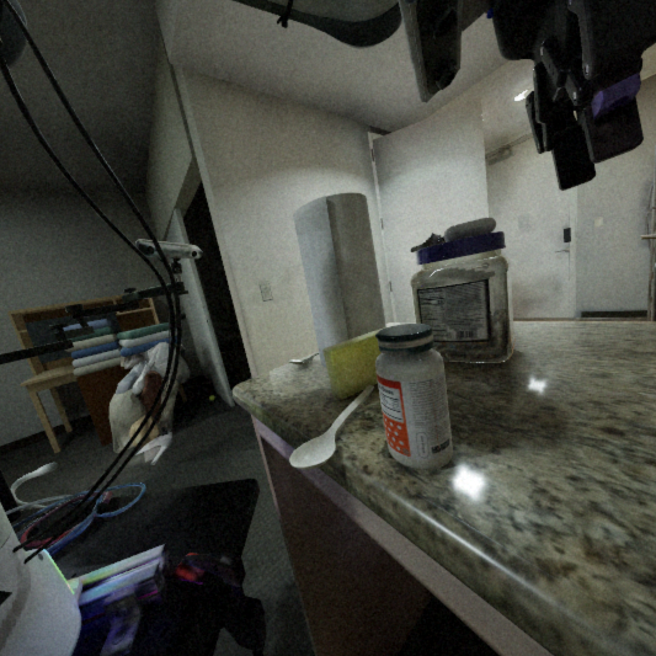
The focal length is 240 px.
[request] Estimate the camera's range to the white paper towel roll at (323, 232). Use m. Roughly is fine.
[reply] 0.39 m.
[request] closer to camera: the white spoon at (312, 456) or the clear jar at (448, 294)?
[reply] It's the white spoon.
[request] The point at (492, 479) is how far from the camera, in m? Roughly is fine.
[reply] I'd estimate 0.18 m.
[request] Checking: how far is the point at (598, 76) from my camera right now, in m? Roughly is fine.
[reply] I'd say 0.17 m.
